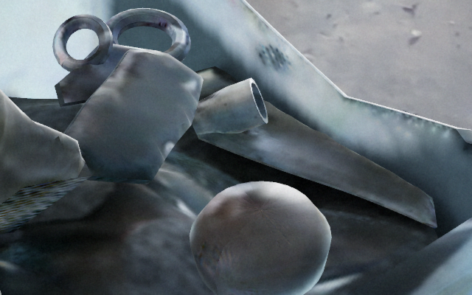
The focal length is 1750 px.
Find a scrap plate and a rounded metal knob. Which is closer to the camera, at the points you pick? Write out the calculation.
Scrap plate: at (295, 144), depth ≈ 54.5 cm
Rounded metal knob: at (237, 260), depth ≈ 44.3 cm
Comparison: 44.3 < 54.5
Closer to the camera: rounded metal knob
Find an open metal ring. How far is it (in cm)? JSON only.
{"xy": [122, 21], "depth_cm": 56.9}
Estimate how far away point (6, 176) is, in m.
0.440
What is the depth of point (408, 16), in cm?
75.5
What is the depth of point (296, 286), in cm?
44.8
